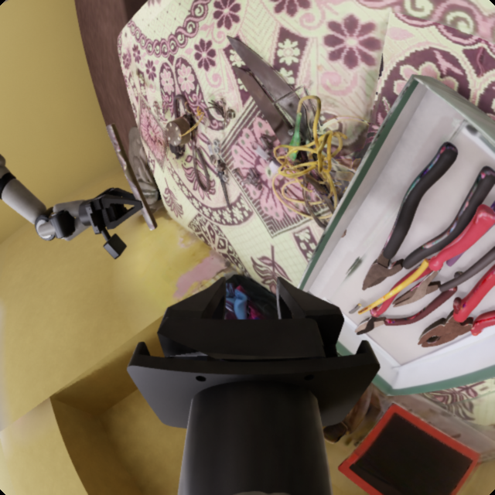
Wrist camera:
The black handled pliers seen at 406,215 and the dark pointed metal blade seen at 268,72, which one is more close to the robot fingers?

black handled pliers

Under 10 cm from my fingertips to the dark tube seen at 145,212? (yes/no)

no

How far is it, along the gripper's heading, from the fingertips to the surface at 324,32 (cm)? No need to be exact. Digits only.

7

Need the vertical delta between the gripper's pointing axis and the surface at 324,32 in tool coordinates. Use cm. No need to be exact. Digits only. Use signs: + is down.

-21

